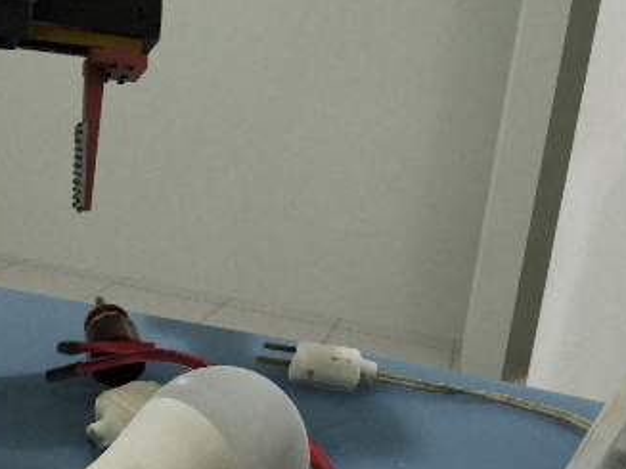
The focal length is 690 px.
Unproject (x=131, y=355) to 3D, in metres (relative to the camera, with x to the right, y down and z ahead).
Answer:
(-0.076, 0.051, 0.299)

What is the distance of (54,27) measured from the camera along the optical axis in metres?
0.321

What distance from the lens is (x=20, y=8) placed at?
284 millimetres

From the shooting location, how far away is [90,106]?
33.5cm

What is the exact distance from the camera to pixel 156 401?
0.217 meters

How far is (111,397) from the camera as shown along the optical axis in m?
0.287

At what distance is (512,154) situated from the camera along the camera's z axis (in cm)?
213.4

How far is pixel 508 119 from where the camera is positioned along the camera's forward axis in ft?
6.942

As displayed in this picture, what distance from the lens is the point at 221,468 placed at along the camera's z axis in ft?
0.653

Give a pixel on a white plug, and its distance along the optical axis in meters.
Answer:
[305, 368], 0.350 meters

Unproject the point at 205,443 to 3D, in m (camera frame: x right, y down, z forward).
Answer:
(-0.030, 0.059, 0.201)
